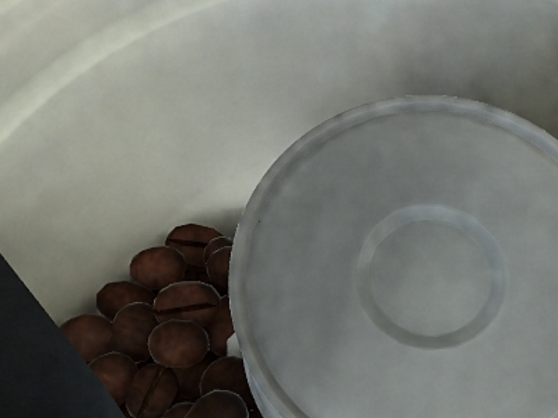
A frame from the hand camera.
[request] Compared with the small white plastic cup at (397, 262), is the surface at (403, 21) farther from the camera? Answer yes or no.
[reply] yes
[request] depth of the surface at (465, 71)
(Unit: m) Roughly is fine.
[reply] about 0.12 m
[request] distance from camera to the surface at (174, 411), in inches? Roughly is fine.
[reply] about 4 in
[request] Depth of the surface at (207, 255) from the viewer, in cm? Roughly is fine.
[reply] about 12 cm
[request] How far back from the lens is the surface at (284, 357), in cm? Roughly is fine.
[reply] about 6 cm
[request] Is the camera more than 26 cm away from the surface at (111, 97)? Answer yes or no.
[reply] no
